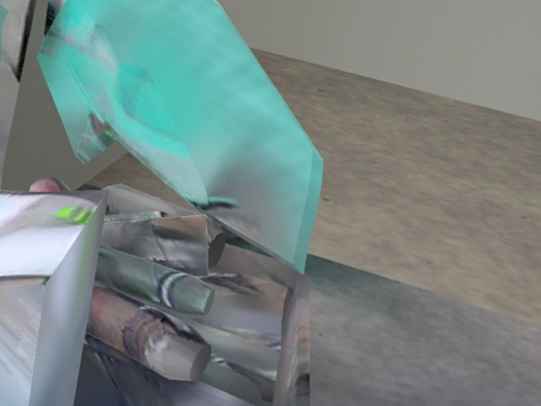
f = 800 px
Straight-line distance, the grey-brown cylinder @ (x=162, y=352) to the turquoise panel @ (x=208, y=114)? In mm, please. Leave out the unit.
233
Tell me the distance from the viewpoint to the turquoise panel @ (x=208, y=114). In mm, please. Leave out the unit.
657
Please tell me the depth of the spot at (x=300, y=293) as seen from the camera. In mm, please. Leave out the unit.
647
Distance from camera: which is greater, the grey-brown cylinder @ (x=162, y=352) or the spot at (x=307, y=296)?
spot at (x=307, y=296)
Estimate the distance from the camera to the spot at (x=210, y=83). In mm, please. Leave out the unit.
650
What is the range offset of the spot at (x=156, y=343) behind the spot at (x=31, y=391)? In mm, please. Leave out the unit.
156
